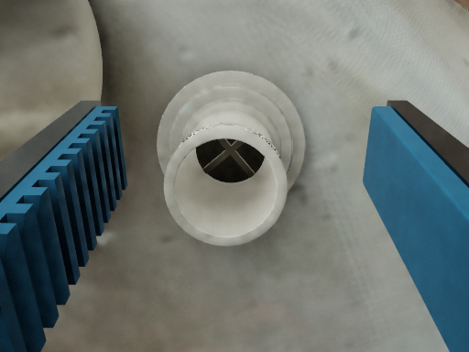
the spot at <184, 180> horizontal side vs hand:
left
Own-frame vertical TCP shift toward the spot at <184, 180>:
down
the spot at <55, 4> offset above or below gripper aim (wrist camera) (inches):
0.8 up
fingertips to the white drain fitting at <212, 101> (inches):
2.5
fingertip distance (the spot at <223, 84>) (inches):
2.6
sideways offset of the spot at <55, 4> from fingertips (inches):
1.9 left
